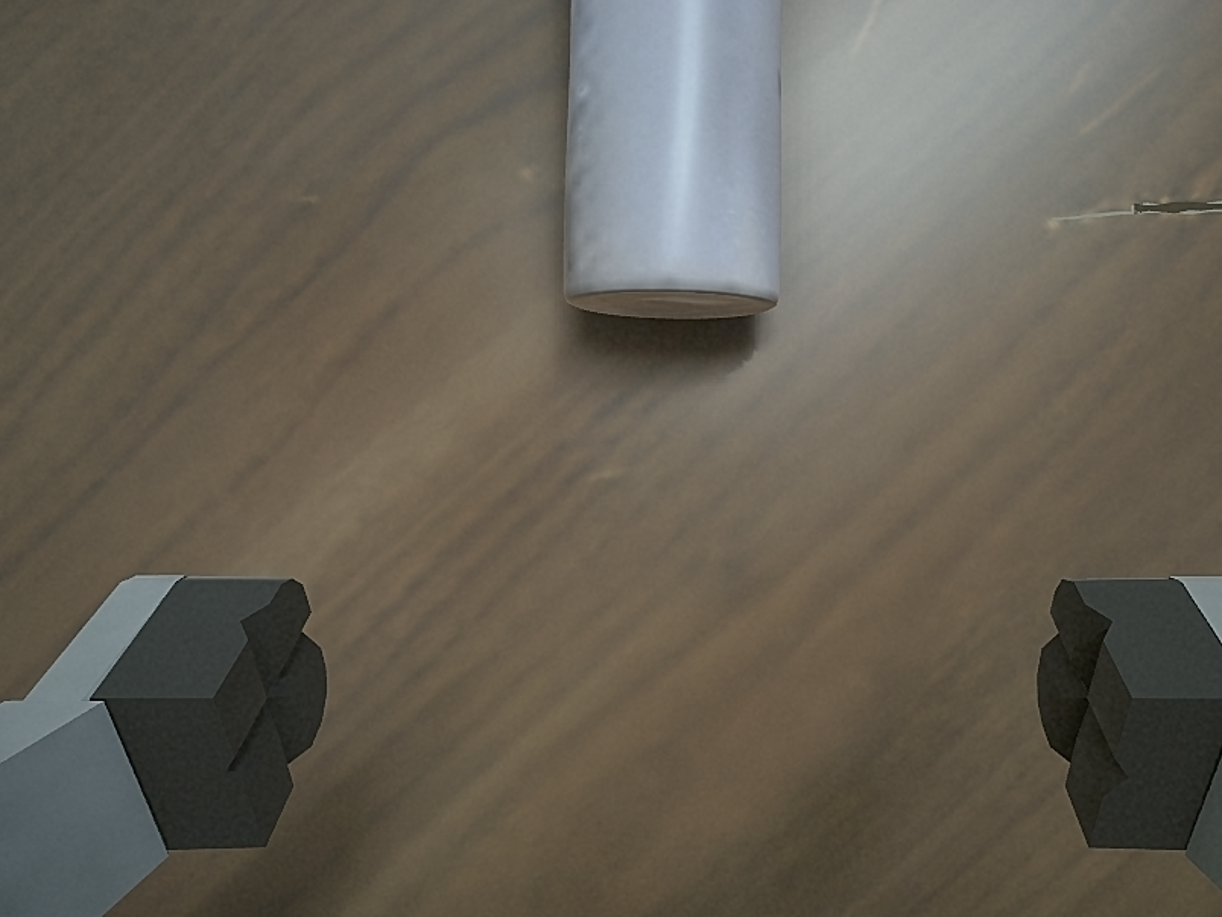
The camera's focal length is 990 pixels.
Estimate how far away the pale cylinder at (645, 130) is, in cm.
15.7
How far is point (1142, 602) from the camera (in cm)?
8.5
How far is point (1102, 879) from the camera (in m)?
0.172
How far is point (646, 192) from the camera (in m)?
0.146
